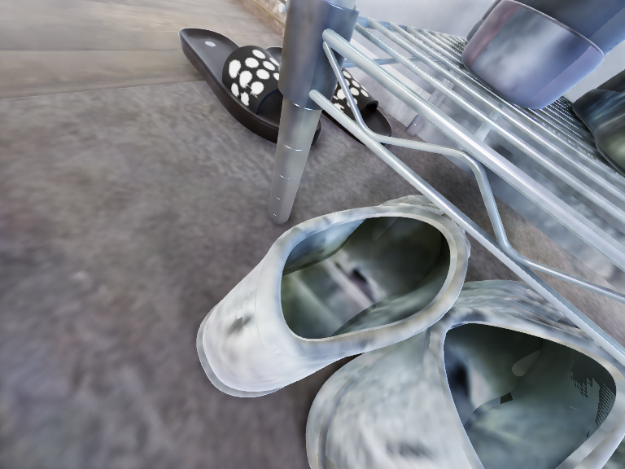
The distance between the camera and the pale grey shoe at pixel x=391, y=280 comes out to 167 mm.
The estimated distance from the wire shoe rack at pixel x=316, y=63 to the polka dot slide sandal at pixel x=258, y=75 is 214 mm.
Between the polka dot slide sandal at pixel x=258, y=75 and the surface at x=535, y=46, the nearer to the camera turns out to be the surface at x=535, y=46.
